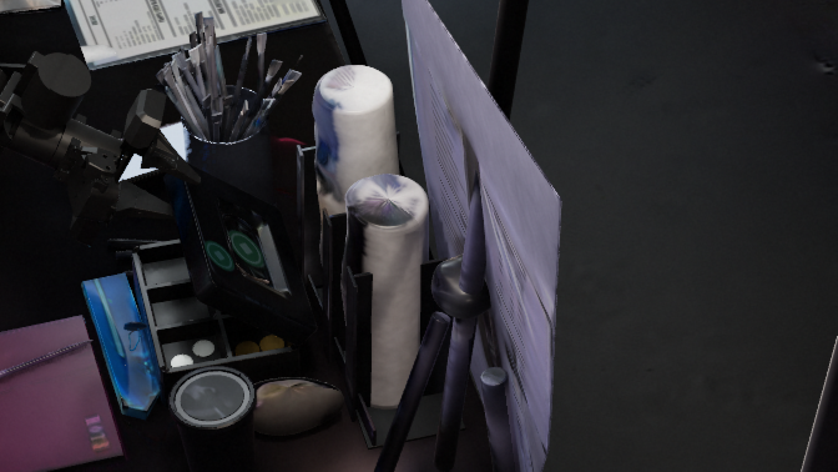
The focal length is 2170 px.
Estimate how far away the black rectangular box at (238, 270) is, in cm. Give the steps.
Physical span: about 18.3 cm
Edge pixels: (137, 301), (294, 254)
Span in the image = sqrt((294 - 137)^2 + (301 - 254)^2) = 164 px
Depth = focal length * physical span / span in the image = 2170 * 18.3 / 164 = 242.1 cm
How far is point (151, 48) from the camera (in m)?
2.79
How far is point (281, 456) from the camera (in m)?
2.33
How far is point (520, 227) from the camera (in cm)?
175.1
